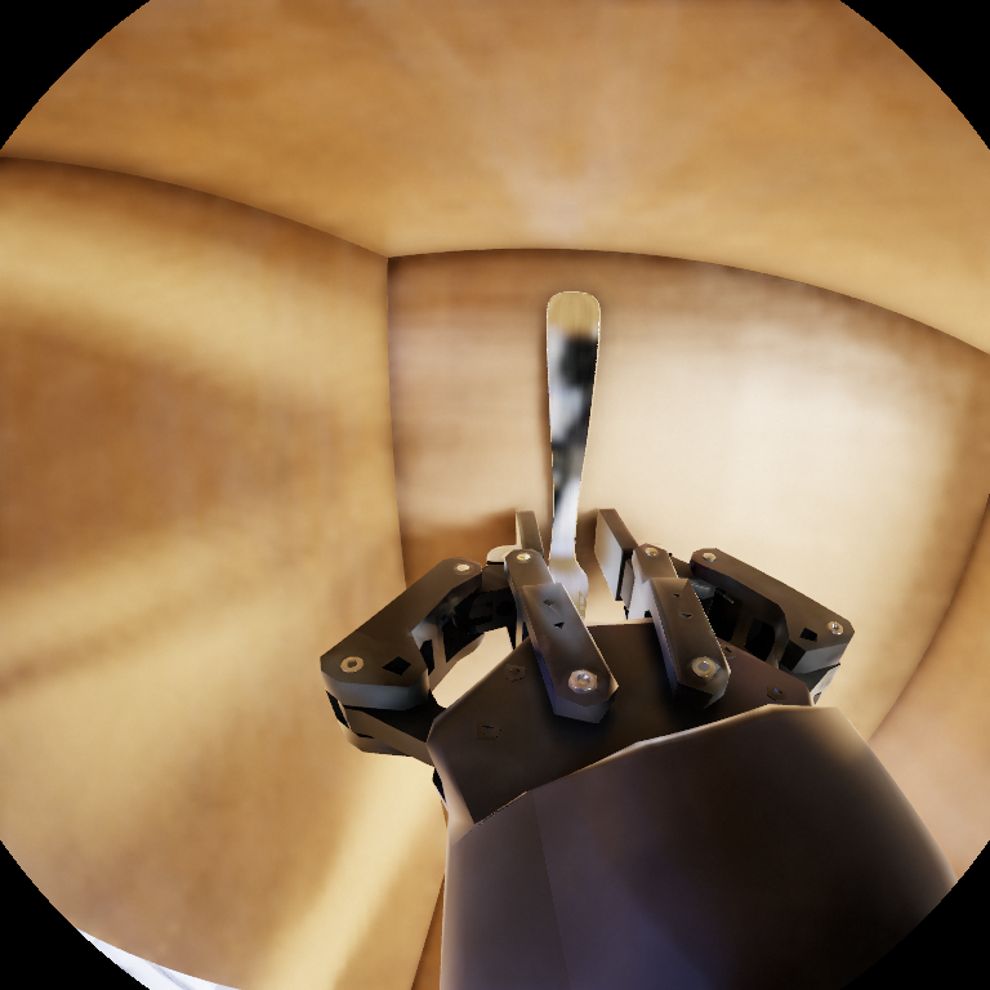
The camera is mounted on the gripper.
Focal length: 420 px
How far forward is the point at (441, 297), measured from the fingertips along where the gripper points? Tell me briefly. Answer: Still 12 mm.
how to center the jaws on the point at (498, 255)? left or right, up or down, how much
Tell me briefly. Answer: Shift 28 mm left and 110 mm up.
Is the point at (462, 542) rightward of where the gripper currently is? Answer: No.
What side-to-side motion aligns the claw with the point at (441, 297)? Tell me briefly. Answer: I'd say 50 mm left.
